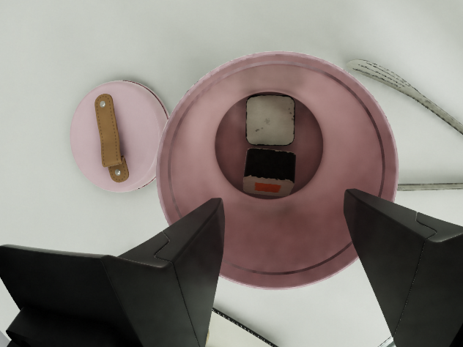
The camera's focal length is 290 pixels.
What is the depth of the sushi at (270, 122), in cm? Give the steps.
Physical size ≈ 4.1 cm
Opposite edges: (270, 94), (270, 145)
Size in pixels = 145 - 94 = 51 px
Depth = focal length × physical size / size in pixels = 290 × 4.1 / 51 = 23.3 cm
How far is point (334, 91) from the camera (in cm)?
14.0
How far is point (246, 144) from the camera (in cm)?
26.0
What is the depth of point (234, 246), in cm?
15.1
